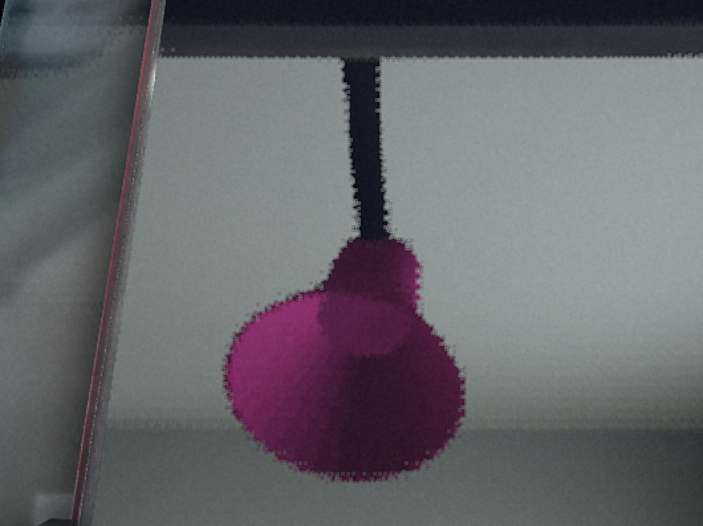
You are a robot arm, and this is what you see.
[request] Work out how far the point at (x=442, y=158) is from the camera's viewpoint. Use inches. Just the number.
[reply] 4.5
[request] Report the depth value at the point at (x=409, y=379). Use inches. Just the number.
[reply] 4.3
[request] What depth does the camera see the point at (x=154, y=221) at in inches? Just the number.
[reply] 4.6
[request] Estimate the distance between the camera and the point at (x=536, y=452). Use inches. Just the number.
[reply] 4.1
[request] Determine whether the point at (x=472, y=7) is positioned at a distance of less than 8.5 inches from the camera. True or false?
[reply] true
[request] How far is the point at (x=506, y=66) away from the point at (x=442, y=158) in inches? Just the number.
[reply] 0.5
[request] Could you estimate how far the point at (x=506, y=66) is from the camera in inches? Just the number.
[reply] 4.6
